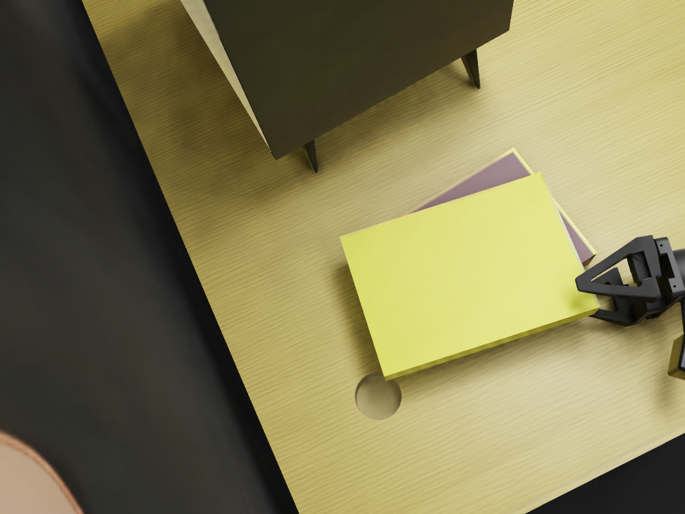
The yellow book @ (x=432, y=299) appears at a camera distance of 80.8 cm.
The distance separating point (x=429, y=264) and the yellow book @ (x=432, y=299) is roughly 4.2 cm.
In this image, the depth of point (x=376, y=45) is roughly 74.7 cm.
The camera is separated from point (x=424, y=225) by 83.8 cm.
